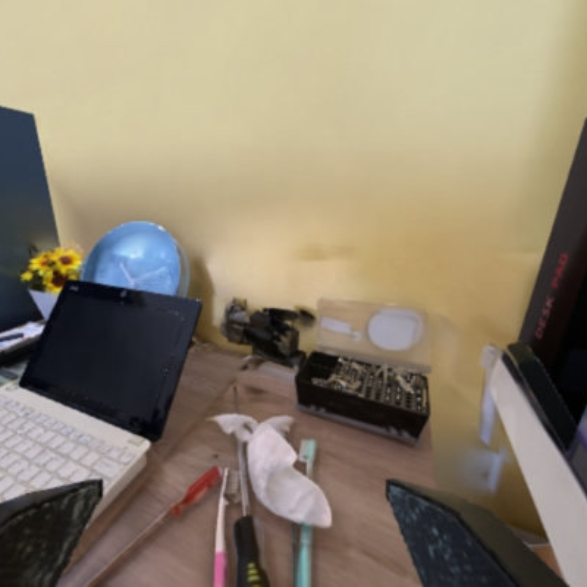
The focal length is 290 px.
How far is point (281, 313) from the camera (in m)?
0.432
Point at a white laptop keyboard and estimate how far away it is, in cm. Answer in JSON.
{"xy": [103, 464], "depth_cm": 28.2}
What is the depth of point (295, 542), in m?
0.233
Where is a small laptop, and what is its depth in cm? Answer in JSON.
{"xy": [138, 373], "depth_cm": 35.4}
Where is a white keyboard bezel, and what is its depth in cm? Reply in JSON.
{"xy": [104, 432], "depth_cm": 32.0}
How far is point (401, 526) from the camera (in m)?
0.075
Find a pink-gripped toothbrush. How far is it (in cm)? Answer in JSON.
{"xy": [228, 486], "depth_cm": 27.5}
